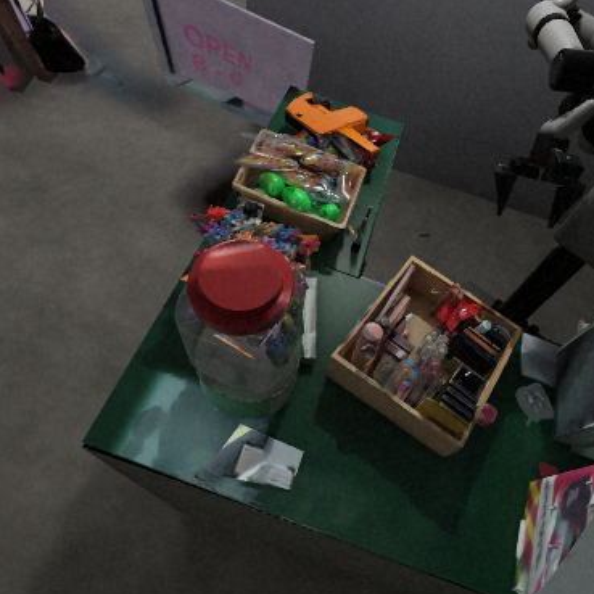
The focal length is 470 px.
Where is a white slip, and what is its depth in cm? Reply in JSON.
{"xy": [251, 456], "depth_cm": 78.7}
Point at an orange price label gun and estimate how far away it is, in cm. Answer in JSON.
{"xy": [317, 118], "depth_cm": 112.2}
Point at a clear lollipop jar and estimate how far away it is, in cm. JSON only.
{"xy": [261, 351], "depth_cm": 58.0}
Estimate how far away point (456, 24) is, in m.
1.96
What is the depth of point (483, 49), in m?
2.00
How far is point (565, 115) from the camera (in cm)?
75.6
